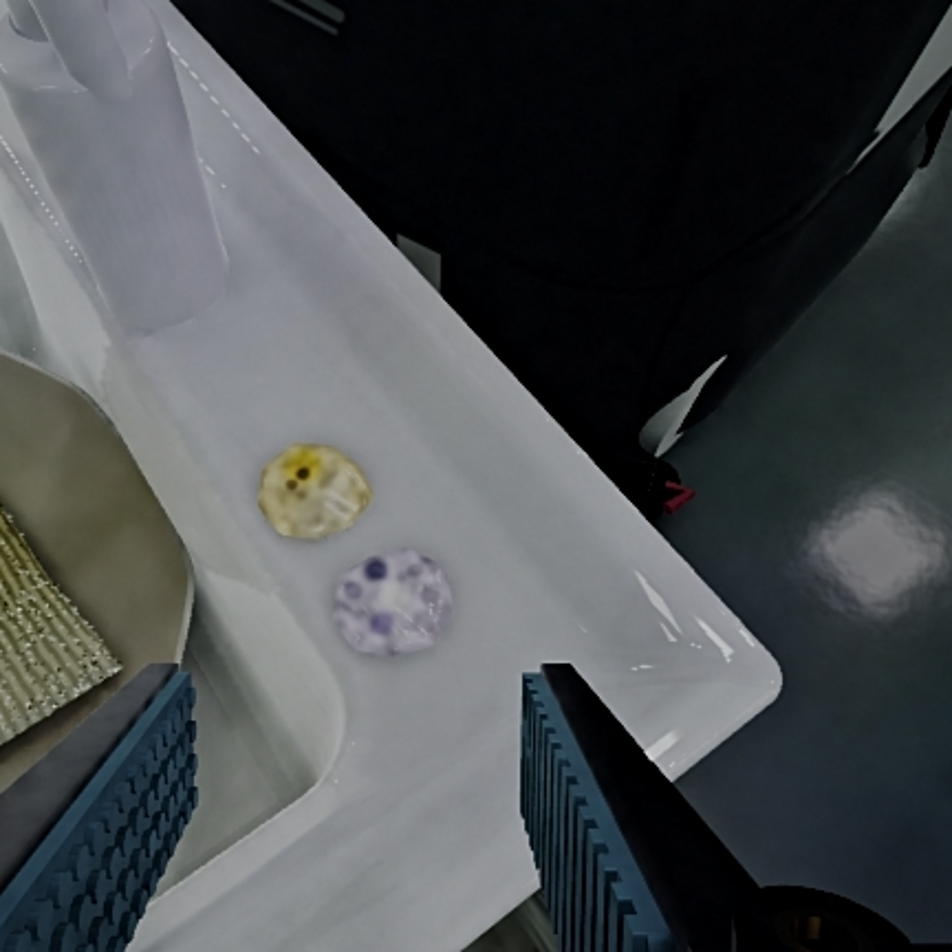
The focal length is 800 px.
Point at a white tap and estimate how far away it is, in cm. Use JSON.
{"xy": [153, 190], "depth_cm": 26.6}
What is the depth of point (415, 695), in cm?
25.3
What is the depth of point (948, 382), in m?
0.88
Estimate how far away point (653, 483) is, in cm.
77.1
